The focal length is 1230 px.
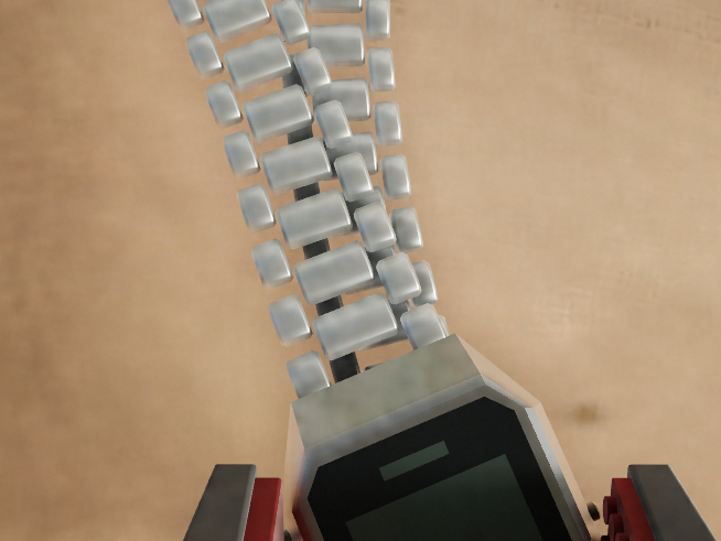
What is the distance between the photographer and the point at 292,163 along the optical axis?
0.504ft

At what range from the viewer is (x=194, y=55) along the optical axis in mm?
157

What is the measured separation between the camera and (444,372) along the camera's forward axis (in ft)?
0.470

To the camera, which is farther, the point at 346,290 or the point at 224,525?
the point at 346,290

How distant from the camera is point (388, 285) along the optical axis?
14.9cm

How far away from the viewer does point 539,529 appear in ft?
0.451

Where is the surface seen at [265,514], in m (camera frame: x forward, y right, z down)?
(0.131, -0.010, 0.026)

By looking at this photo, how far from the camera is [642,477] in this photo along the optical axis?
0.446 feet

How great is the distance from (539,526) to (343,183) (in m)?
0.048

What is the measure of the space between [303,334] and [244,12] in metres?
0.043

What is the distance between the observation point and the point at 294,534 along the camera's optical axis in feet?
0.462

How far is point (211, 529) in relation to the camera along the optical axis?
126mm

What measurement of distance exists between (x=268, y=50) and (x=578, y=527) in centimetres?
7.0

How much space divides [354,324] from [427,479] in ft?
0.069

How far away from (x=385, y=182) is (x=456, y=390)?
0.100ft

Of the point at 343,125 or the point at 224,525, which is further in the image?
the point at 343,125

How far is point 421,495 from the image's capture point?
5.45 inches

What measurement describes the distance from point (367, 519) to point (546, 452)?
0.071ft

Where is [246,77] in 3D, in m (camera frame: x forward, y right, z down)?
(0.157, -0.014, -0.024)

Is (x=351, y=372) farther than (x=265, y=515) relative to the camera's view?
Yes

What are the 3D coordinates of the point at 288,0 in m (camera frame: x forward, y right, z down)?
(0.159, -0.009, -0.035)
